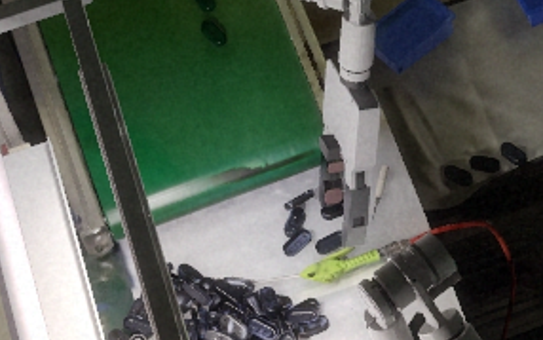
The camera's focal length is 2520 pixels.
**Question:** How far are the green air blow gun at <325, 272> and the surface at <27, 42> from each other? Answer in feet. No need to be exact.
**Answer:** 2ft

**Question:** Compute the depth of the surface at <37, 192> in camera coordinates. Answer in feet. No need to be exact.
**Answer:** 13ft

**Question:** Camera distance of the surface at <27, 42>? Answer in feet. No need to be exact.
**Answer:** 15ft

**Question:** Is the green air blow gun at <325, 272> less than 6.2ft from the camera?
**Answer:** no

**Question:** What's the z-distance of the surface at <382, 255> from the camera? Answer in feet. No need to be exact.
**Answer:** 14ft

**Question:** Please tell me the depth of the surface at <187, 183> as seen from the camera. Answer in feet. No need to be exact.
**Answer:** 14ft

